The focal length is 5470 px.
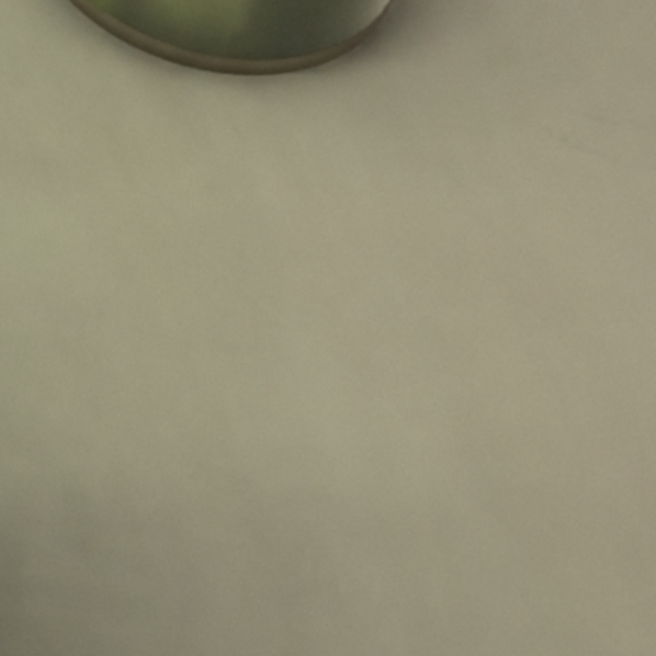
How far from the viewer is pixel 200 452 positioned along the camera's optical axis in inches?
28.92

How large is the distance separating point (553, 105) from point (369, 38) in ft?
0.093

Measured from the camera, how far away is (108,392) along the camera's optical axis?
0.738 meters

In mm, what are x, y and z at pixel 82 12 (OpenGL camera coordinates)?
(-35, 45, -786)

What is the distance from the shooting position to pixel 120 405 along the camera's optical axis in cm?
73.7

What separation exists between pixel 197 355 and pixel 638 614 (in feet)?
0.229

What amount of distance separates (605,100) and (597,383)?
0.186 ft

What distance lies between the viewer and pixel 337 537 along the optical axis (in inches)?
28.75

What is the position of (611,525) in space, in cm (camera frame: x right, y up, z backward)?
(3.8, -2.7, -74.3)

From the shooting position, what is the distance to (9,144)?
2.511 ft

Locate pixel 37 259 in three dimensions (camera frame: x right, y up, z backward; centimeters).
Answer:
(-4.0, 0.9, -75.2)

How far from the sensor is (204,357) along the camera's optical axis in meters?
0.747

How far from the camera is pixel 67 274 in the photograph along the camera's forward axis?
751 mm

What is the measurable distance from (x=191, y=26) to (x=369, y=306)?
5.0 centimetres

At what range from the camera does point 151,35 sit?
78.2cm

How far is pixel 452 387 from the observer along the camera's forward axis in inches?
29.68
